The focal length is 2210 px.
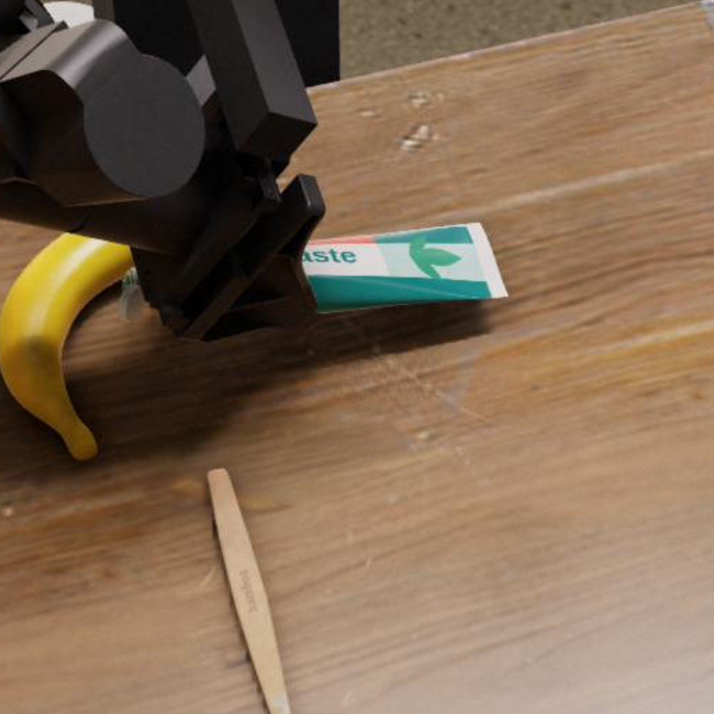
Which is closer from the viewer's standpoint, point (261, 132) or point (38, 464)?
point (261, 132)

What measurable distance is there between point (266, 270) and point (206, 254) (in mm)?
49

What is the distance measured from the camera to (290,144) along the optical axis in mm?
911

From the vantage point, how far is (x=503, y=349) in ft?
3.562

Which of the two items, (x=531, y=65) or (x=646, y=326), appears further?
(x=531, y=65)

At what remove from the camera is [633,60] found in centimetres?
121.1

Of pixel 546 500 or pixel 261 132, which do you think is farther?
pixel 546 500

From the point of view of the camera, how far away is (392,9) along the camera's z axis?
2482 mm

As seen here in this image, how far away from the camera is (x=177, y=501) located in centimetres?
103.0

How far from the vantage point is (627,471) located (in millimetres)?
1040

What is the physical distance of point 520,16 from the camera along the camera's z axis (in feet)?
8.117

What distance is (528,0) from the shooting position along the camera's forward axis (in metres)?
2.490

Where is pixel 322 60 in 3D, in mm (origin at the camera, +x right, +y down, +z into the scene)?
(-22, -189, 1412)

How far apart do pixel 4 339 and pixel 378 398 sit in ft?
0.594

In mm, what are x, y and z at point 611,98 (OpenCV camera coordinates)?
(138, -140, 1193)

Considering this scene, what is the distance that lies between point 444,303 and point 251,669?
0.750 feet

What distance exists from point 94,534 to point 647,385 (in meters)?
0.276
